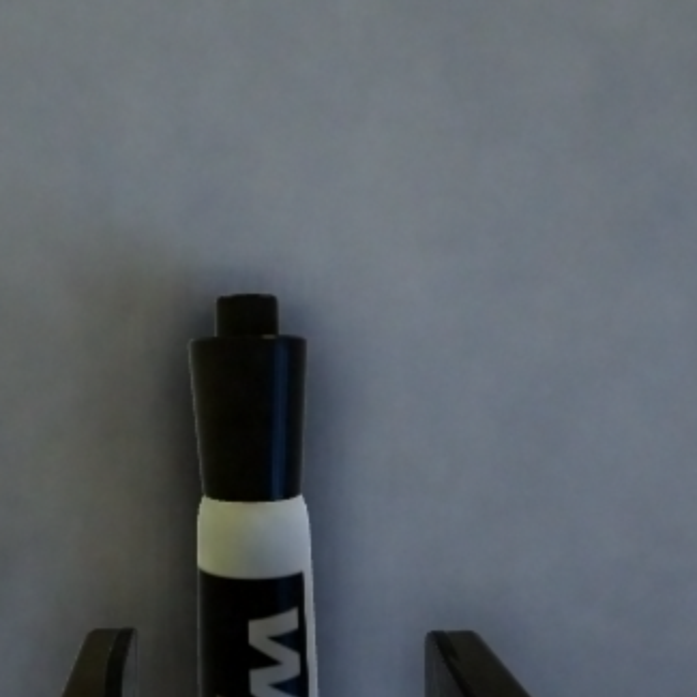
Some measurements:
pixel 185,447 camera range	12 centimeters.
distant one of pixel 620,3, pixel 215,614	Pixel 620,3.
depth at pixel 116,93	12 centimeters.
